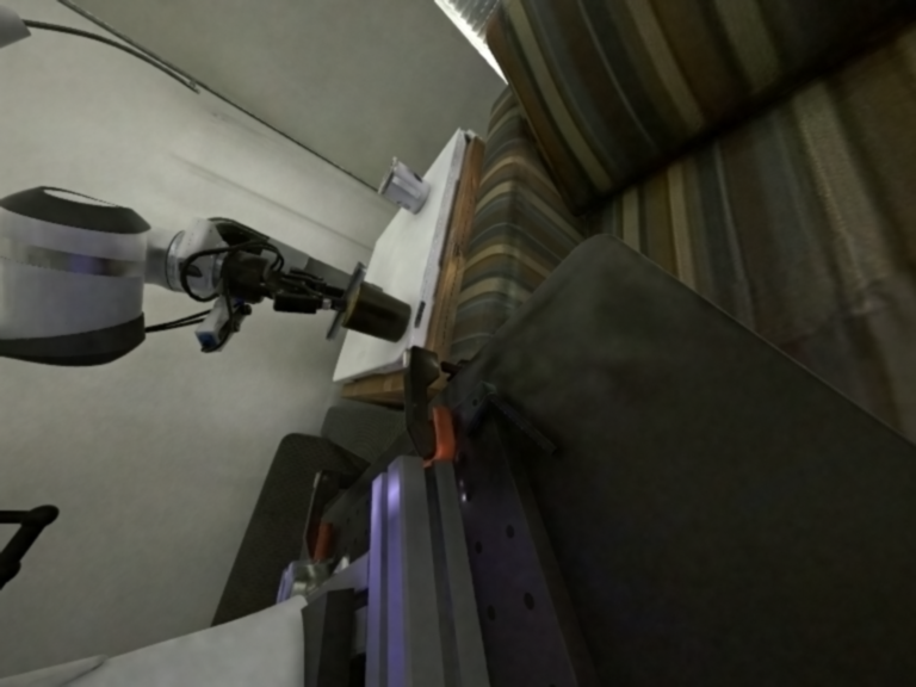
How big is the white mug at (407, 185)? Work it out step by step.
Physical size ≈ 8.6 cm
Endpoints: (396, 203), (416, 173)
Apparent size = sqrt((416 - 396)^2 + (203 - 173)^2) = 36 px
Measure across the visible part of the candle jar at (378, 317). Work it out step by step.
Physical size ≈ 8.2 cm
Endpoints: (370, 335), (389, 294)
Apparent size = sqrt((389 - 370)^2 + (335 - 294)^2) = 45 px
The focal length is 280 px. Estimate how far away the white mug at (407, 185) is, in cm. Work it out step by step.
Depth = focal length * physical size / apparent size = 280 * 8.6 / 36 = 66.9 cm
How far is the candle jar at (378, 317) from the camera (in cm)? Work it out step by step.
Depth = focal length * physical size / apparent size = 280 * 8.2 / 45 = 51.0 cm
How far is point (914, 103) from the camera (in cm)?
26.9
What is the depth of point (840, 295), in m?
0.270
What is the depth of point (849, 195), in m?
0.284
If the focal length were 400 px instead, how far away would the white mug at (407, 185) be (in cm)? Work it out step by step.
Depth = focal length * physical size / apparent size = 400 * 8.6 / 36 = 95.6 cm
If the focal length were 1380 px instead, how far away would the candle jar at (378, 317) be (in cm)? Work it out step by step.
Depth = focal length * physical size / apparent size = 1380 * 8.2 / 45 = 251.5 cm
